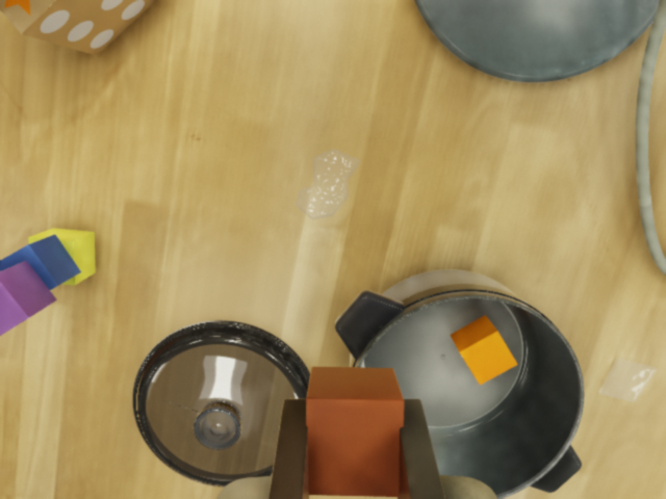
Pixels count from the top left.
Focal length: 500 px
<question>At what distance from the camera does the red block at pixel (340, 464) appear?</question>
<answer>Looks like 126 mm.</answer>
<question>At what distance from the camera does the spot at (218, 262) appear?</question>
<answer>Looks like 308 mm.</answer>
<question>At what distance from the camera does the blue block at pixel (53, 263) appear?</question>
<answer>Looks like 264 mm.</answer>
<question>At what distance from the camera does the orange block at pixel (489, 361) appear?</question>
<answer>Looks like 292 mm.</answer>
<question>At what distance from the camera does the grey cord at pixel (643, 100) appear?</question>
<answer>Looks like 259 mm.</answer>
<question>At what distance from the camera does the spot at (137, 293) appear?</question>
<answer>Looks like 314 mm.</answer>
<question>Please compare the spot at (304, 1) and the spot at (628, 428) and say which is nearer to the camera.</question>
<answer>The spot at (304, 1) is closer to the camera.</answer>
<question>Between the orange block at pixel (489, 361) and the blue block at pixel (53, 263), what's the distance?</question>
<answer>Approximately 248 mm.</answer>
